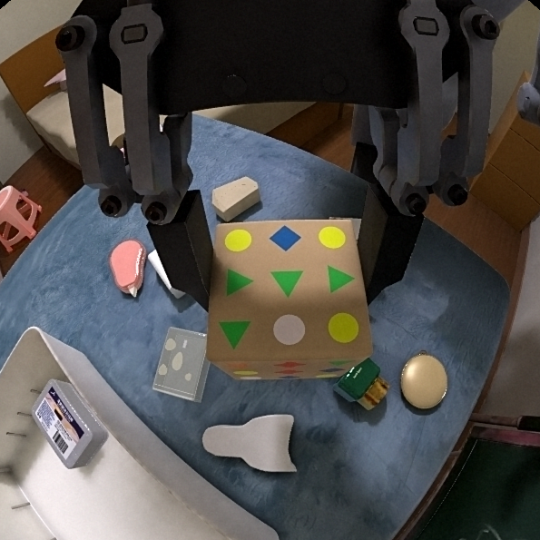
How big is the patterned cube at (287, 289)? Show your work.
Actual size ~ 6.7 cm
Opposite edges: (286, 220), (290, 379)
Size in the image = sqrt((290 - 286)**2 + (379 - 220)**2) = 159 px
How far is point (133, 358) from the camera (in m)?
0.283
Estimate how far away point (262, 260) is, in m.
0.101
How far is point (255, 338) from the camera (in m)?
0.090
